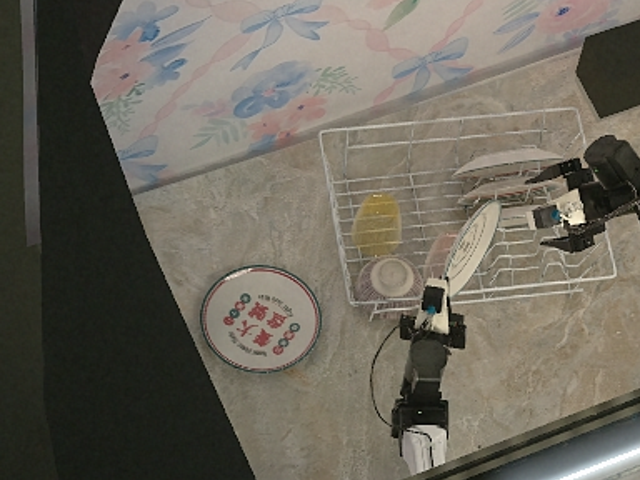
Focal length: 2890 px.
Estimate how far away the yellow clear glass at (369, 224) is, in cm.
481.7
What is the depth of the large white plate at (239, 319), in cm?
470.5
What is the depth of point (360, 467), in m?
4.613
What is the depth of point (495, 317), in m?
4.782
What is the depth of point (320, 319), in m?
4.705
